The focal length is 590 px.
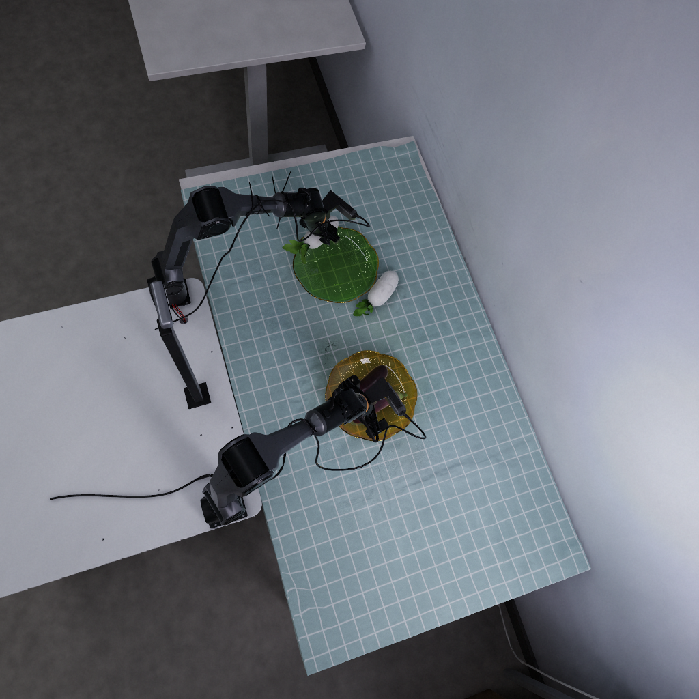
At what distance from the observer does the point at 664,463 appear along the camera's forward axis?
117.1 cm

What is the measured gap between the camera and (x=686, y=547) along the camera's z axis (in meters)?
1.17

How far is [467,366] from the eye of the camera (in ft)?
5.50

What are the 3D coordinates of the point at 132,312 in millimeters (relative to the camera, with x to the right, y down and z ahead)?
(-596, -100, 1611)

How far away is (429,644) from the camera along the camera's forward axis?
2117mm

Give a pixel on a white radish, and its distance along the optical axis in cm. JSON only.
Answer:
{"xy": [384, 283], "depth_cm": 167.5}

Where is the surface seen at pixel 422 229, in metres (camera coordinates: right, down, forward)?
(0.223, -0.370, 1.804)

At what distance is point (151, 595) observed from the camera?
2.06 m

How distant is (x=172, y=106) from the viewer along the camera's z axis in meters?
2.74

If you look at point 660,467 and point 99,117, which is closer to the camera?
point 660,467

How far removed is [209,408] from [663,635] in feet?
3.94

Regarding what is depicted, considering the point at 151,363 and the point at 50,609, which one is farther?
the point at 50,609

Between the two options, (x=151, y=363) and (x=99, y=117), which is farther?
(x=99, y=117)

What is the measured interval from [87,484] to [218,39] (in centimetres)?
149.0

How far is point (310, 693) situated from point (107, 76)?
275.4 cm

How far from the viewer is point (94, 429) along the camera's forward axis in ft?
4.91

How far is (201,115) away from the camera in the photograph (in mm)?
2743

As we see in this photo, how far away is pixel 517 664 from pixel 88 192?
2.56 metres
